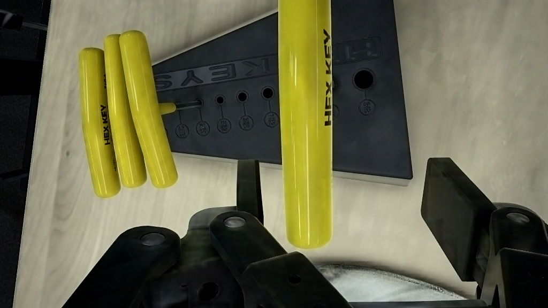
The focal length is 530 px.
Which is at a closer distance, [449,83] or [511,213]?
[511,213]

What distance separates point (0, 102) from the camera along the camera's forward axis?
4.369ft

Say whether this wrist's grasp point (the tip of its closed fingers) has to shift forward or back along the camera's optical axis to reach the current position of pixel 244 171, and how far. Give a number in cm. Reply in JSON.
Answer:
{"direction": "back", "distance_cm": 1.9}

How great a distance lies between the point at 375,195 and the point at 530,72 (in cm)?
13.3

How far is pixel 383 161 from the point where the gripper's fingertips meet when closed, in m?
0.161

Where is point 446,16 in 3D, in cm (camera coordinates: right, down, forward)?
(11.7, -9.4, 35.7)

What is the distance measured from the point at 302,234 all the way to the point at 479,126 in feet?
0.713

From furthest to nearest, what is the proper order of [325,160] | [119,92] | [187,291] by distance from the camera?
[119,92], [325,160], [187,291]

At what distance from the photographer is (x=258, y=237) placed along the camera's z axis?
0.116 metres

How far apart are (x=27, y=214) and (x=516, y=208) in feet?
1.233

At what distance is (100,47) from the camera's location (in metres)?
0.386

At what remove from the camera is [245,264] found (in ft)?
0.347

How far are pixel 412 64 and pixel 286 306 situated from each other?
11.95 inches

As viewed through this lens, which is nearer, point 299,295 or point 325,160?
point 299,295

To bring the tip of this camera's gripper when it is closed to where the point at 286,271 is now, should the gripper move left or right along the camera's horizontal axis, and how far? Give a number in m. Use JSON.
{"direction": "left", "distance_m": 0.019}

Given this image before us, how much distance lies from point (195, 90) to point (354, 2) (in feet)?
0.390

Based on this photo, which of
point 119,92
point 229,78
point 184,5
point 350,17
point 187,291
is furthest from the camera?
point 184,5

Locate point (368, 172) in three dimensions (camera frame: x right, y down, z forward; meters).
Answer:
(0.060, 0.012, 0.331)

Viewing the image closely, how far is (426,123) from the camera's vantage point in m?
0.367

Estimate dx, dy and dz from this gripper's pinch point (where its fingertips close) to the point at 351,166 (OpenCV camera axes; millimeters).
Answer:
(28, -2, 160)

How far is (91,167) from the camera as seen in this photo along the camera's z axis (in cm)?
27.9

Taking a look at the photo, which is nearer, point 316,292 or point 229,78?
point 316,292

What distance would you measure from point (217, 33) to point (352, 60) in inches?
4.18

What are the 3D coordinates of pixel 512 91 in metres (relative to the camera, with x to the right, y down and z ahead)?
(0.163, -0.043, 0.358)

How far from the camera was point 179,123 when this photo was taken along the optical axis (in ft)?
1.192

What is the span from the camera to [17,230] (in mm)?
1367

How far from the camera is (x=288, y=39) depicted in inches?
7.26
